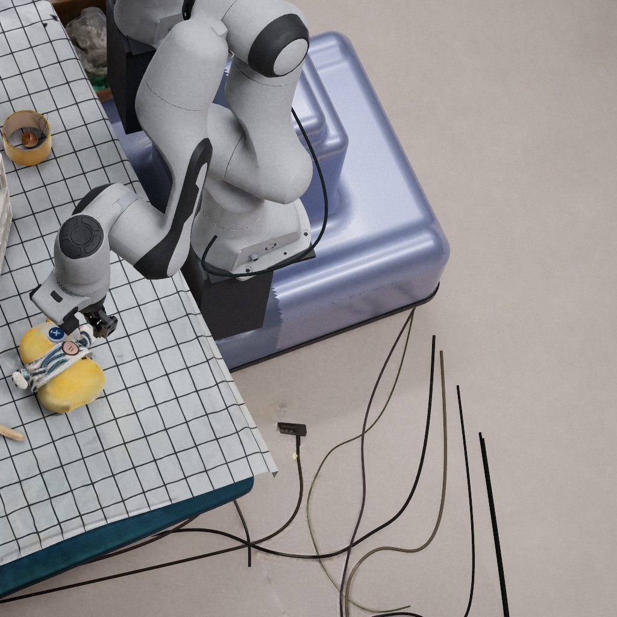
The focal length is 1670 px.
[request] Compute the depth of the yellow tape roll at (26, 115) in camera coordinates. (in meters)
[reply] 3.10
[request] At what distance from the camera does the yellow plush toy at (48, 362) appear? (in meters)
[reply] 2.86
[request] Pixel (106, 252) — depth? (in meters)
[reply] 2.59
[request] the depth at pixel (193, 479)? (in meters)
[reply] 2.91
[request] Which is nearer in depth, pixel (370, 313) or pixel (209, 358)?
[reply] pixel (209, 358)
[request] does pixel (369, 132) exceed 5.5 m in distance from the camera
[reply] No.
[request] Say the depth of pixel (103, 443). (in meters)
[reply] 2.92
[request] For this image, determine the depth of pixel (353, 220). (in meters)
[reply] 3.53
